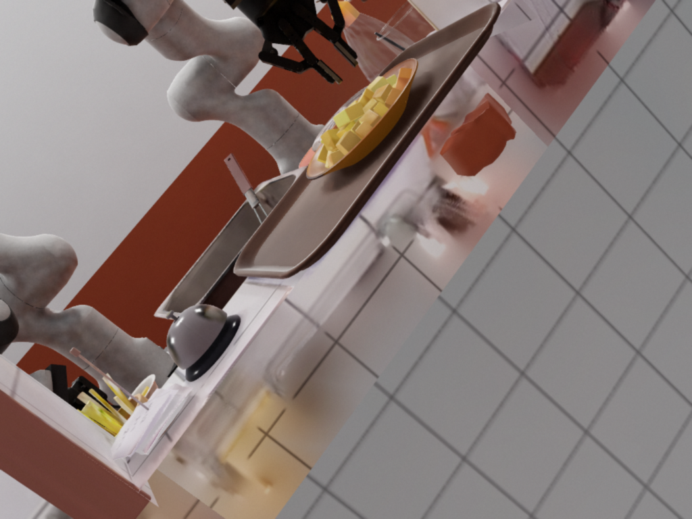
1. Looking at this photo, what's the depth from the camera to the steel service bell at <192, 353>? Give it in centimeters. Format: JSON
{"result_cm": 91.4}
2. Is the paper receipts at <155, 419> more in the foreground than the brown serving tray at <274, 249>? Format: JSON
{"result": true}
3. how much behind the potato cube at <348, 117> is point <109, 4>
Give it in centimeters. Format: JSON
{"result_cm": 44.5}
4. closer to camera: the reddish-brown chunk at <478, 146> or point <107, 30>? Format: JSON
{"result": "reddish-brown chunk at <478, 146>"}
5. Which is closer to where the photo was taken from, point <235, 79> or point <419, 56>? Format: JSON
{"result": "point <419, 56>"}
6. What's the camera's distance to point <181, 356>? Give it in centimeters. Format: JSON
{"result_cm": 92.0}
